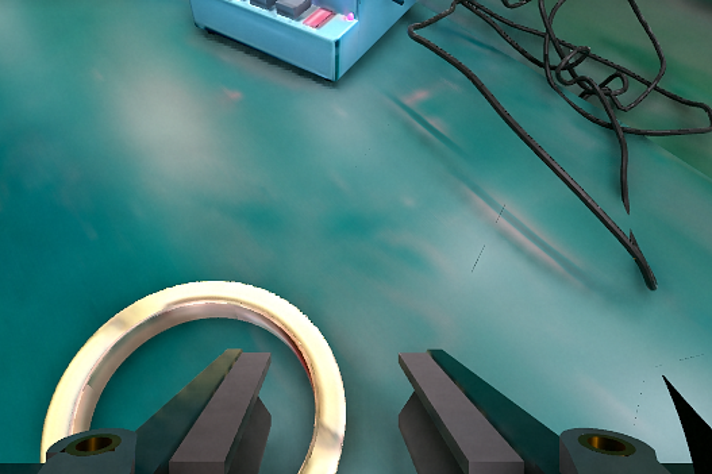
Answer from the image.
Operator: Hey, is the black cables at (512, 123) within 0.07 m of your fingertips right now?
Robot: no
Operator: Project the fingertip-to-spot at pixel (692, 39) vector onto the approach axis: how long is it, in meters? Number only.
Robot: 0.200
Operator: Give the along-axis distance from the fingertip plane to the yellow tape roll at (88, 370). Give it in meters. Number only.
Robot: 0.034
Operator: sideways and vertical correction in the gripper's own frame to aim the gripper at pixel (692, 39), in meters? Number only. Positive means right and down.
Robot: [0.244, -0.170]
